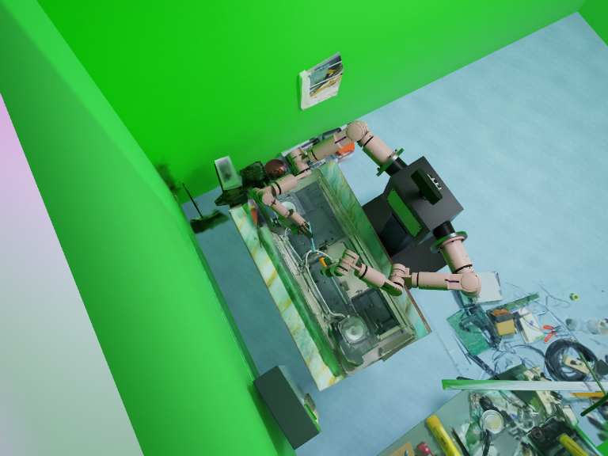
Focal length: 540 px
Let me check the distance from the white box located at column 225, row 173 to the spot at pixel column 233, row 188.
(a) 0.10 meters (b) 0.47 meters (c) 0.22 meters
(a) 0.10 meters
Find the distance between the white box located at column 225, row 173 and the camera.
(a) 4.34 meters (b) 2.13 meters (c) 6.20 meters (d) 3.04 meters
(d) 3.04 meters
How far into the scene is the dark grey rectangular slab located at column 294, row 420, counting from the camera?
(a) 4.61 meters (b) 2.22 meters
(b) 2.22 meters
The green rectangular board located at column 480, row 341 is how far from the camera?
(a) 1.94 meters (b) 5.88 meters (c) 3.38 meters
(c) 3.38 meters
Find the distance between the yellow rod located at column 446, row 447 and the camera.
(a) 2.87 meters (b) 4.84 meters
(a) 2.87 meters
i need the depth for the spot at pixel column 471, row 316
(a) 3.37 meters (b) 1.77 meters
(a) 3.37 meters
